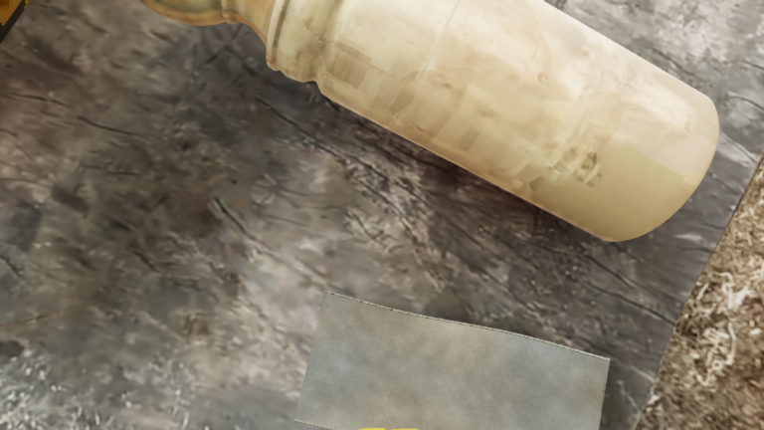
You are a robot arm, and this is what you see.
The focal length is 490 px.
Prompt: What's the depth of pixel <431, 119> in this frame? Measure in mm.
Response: 197

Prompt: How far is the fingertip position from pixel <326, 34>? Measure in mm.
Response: 150

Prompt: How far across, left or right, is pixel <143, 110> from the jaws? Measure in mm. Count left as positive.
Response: +134

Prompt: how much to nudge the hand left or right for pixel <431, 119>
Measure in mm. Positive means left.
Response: -21

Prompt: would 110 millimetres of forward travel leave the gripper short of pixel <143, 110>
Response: yes

